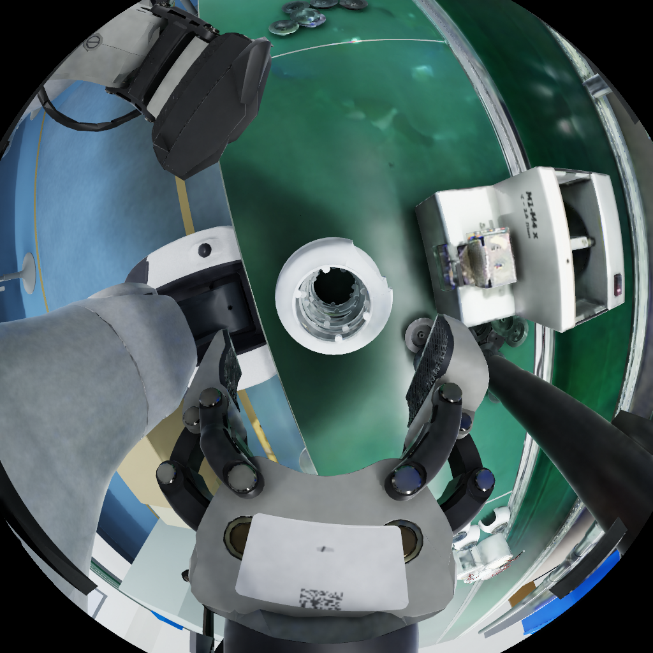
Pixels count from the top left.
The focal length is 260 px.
Quick one: is the empty housing at (340, 252) under 100 mm wide? Return a boolean.
True
how far is the empty housing at (340, 252) from the screw feeder machine at (542, 259) in real life
154 mm
